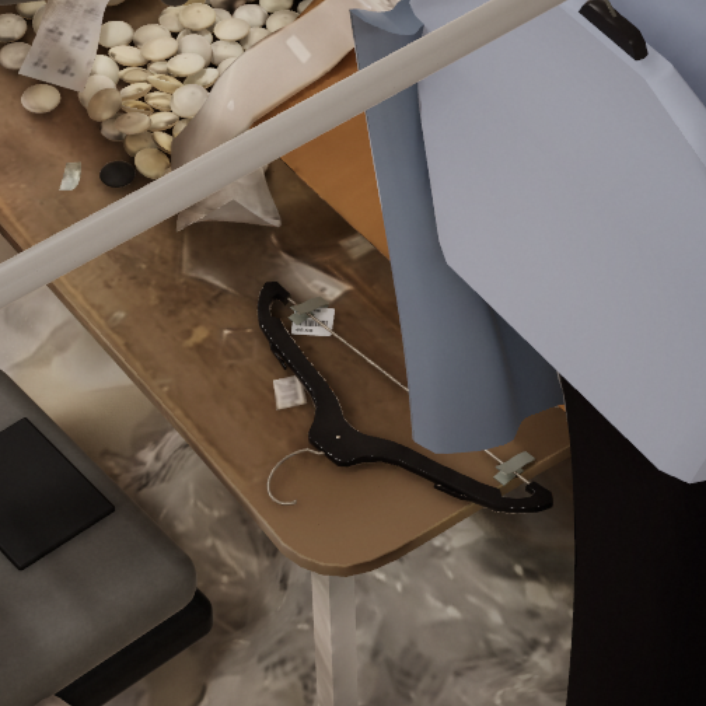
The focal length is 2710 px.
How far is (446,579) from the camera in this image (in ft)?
11.00

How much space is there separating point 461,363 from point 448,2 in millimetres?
436

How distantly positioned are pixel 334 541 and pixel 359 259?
38.5 cm

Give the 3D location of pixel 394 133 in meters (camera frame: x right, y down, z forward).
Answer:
(0.034, -0.179, 2.208)

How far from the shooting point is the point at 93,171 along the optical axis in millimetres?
3051

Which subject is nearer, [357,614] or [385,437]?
[385,437]

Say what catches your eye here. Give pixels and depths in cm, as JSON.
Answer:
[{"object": "black hanger", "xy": [338, 444], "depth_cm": 276.6}, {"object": "white label strip", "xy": [56, 49], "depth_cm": 314.1}, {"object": "beige round security tag", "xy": [142, 122], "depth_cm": 305.3}]

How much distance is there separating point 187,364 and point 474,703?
2.223 ft

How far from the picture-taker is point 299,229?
298.6 centimetres

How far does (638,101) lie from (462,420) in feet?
2.03

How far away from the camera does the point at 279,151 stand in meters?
1.74

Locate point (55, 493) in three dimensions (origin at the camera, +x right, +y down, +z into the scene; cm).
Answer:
(-37.8, 17.9, 343.5)

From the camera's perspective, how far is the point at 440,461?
2.77 m

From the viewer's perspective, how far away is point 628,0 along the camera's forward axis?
2082 mm

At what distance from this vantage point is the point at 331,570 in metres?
2.69

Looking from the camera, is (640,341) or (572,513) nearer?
(640,341)

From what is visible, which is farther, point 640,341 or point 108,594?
point 108,594

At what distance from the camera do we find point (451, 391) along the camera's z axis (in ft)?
8.00
